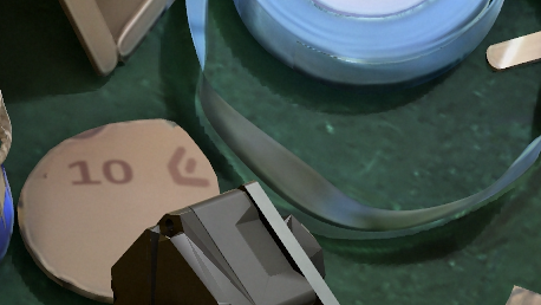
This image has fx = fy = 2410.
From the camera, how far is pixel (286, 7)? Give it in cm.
73.8 cm
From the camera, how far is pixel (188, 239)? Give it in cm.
41.2 cm
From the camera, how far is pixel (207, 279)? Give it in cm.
40.9 cm
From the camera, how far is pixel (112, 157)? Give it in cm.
72.8 cm
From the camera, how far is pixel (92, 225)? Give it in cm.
71.7 cm
